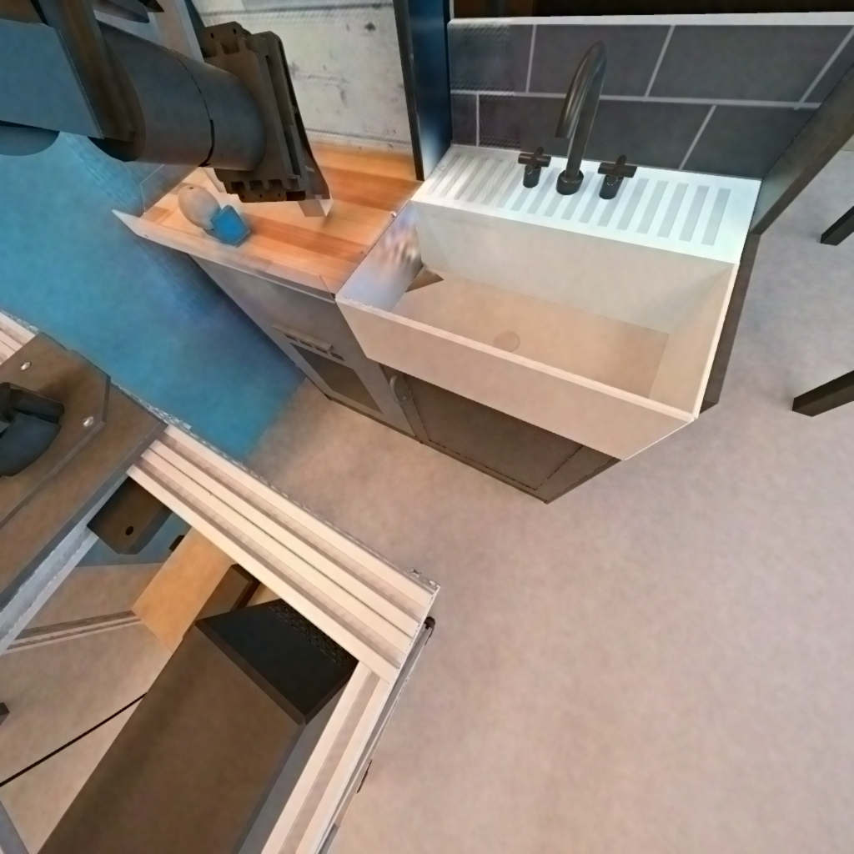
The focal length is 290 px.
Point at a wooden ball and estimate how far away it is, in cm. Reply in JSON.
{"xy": [188, 200], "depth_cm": 33.1}
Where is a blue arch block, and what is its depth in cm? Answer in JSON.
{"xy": [229, 219], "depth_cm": 35.5}
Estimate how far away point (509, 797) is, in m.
0.53
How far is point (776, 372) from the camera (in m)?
0.74
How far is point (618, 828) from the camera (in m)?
0.49
